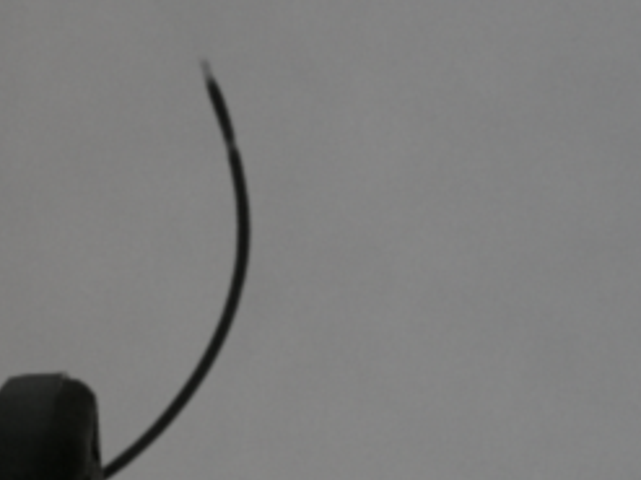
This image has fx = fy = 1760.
Not the pixel distance, the real one: how far is pixel (445, 84) from pixel (515, 227)?
Answer:
2.4 cm
Give me the depth of pixel (515, 227).
Answer:
26.6 cm
Is pixel (406, 276) out past 10 cm from the camera?
Answer:
Yes
Can you tell how far pixel (260, 304) is from the camera?
Answer:
27.9 cm
